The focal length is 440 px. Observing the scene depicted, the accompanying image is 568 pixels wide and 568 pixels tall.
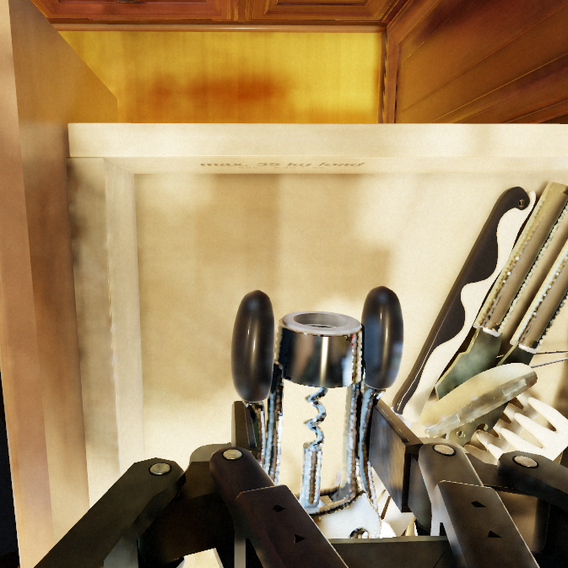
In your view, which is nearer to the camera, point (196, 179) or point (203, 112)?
point (196, 179)

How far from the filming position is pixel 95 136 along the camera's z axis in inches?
7.78

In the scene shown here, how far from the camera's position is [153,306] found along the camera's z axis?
278 mm

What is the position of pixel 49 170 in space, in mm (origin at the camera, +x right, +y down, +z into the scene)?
(-100, -49, 178)

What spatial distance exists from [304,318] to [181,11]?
0.86 metres

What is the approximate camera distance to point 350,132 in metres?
0.21

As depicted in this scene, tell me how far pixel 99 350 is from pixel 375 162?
0.561ft

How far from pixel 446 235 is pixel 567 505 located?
0.21 meters

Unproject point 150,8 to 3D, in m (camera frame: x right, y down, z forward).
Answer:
(-0.247, -0.503, 0.794)

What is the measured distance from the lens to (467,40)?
23.78 inches

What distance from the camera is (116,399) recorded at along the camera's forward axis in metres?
0.22

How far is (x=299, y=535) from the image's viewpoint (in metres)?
0.08

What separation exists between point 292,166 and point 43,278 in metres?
0.14

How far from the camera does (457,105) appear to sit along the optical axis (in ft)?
2.11

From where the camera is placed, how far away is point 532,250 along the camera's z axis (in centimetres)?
28.9

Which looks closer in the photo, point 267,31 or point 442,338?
point 442,338

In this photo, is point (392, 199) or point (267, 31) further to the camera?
point (267, 31)
